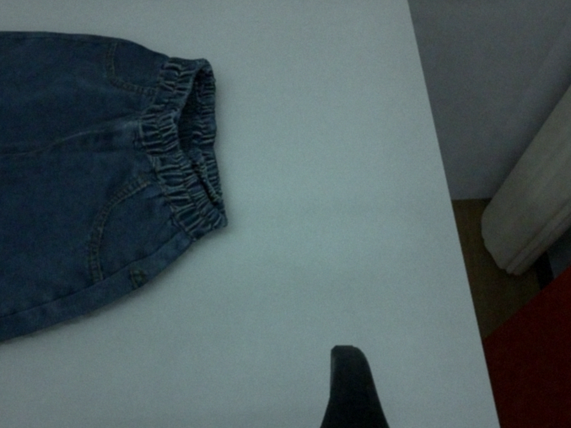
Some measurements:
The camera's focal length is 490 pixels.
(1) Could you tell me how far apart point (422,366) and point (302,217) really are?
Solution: 17.6 centimetres
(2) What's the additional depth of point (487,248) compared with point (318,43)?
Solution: 64.3 centimetres
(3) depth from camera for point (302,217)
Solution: 48.6 centimetres
